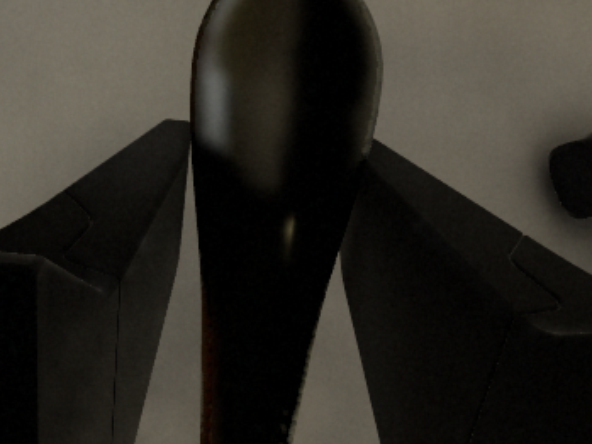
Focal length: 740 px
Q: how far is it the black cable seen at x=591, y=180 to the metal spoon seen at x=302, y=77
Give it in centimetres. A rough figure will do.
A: 17 cm
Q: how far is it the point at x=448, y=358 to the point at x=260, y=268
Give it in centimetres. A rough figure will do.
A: 3 cm
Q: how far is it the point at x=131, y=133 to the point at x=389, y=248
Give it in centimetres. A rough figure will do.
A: 12 cm
